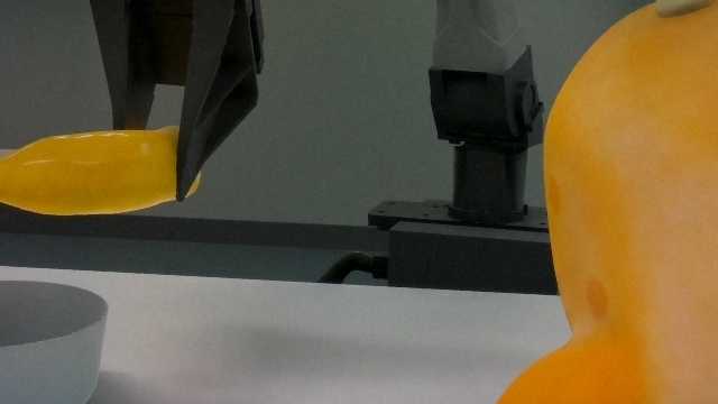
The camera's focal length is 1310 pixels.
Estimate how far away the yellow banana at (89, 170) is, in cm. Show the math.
True size ≈ 3.7 cm
Endpoints: (87, 132), (93, 214)
Size in the image = √((93 - 87)² + (214 - 132)²) = 82 px
Depth = focal length · true size / size in the image = 1310 · 3.7 / 82 = 59.1 cm
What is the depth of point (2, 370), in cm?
59.4
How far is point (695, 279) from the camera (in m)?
0.30
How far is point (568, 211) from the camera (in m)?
0.34
